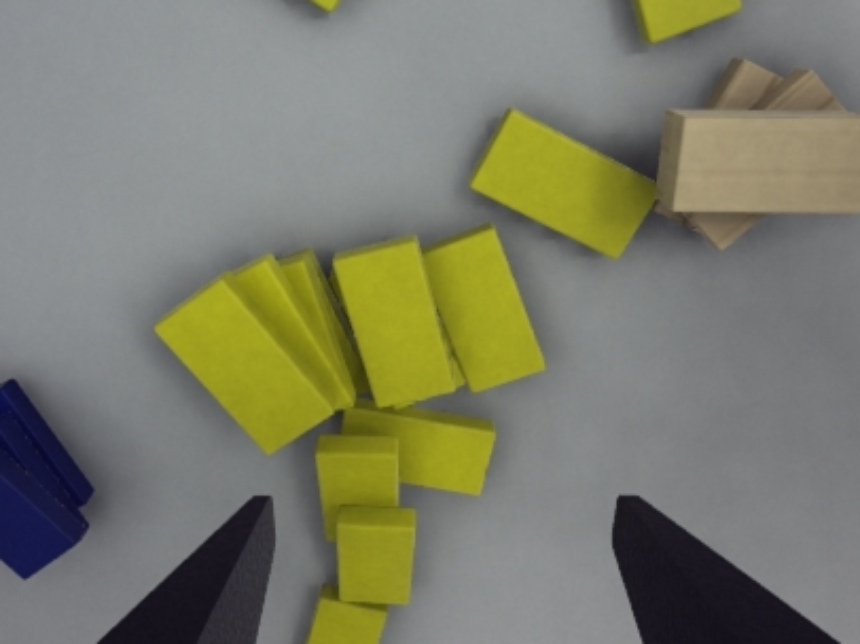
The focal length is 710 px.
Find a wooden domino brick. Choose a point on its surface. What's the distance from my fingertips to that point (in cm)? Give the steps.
Where the fingertips would meet: at (444, 516), depth: about 10.7 cm
Wooden domino brick: at (772, 155), depth: about 14.6 cm
Forward = object depth - fingertip depth = 14.6 - 10.7 = 3.9 cm
Right of the fingertips: about 7.1 cm
Down from the fingertips: about -5.9 cm
Distance = sqrt(forward^2 + right^2 + down^2) = sqrt(3.9^2 + 7.1^2 + (-5.9)^2) = 10.0 cm
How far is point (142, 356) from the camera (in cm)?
19.7
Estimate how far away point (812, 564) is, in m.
0.213
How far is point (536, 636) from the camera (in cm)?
22.4
